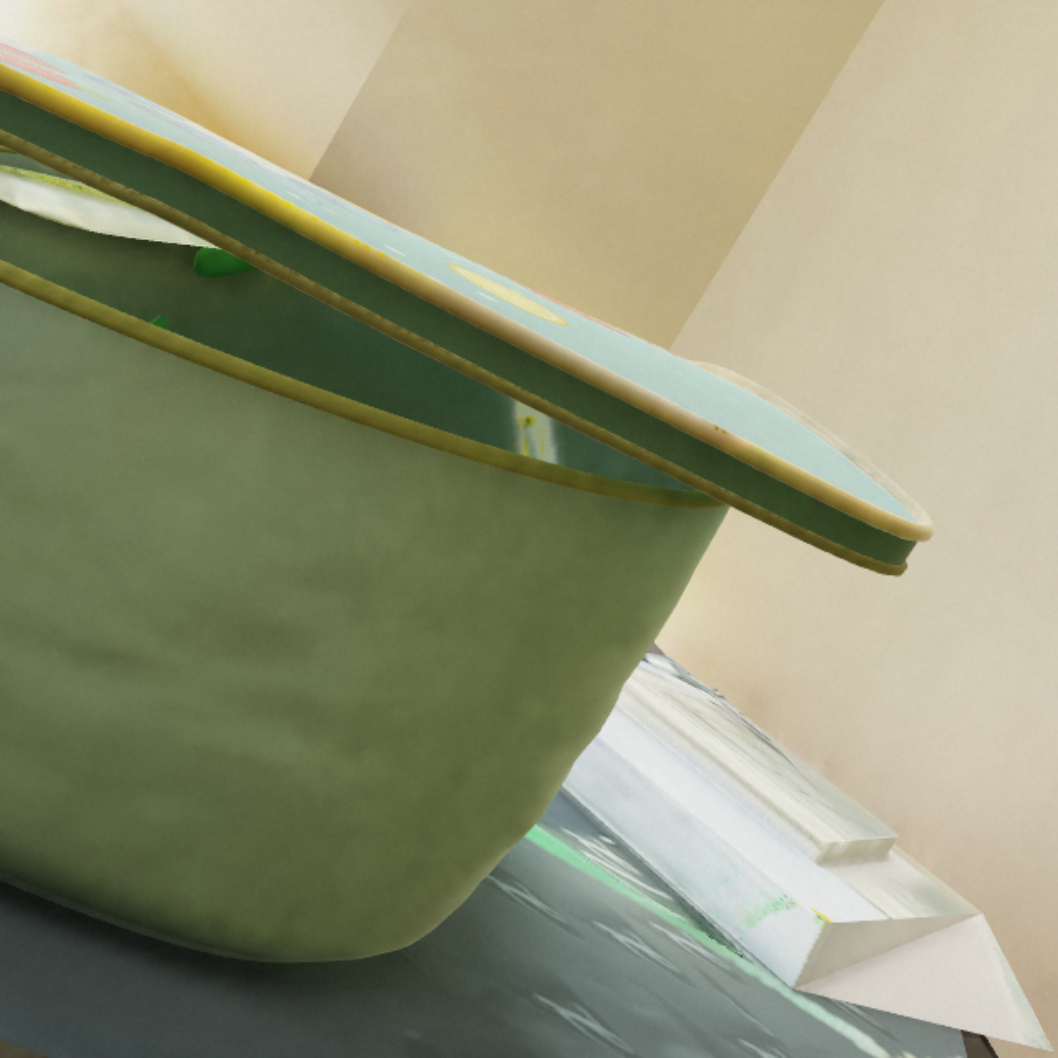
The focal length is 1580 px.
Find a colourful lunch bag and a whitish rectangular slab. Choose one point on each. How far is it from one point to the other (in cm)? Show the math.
Colourful lunch bag: pixel (432, 514), depth ≈ 28.9 cm
Whitish rectangular slab: pixel (686, 723), depth ≈ 58.5 cm
Difference across the image ≈ 9.1 cm
Depth difference = 58.5 - 28.9 = 29.6 cm
Total distance = √(difference across the image² + depth difference²) = √(9.1² + 29.6²) = 31.0 cm
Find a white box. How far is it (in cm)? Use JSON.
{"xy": [837, 926], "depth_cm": 50.3}
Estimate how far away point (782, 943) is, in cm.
49.5
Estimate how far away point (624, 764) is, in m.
0.532
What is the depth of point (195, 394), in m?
0.275
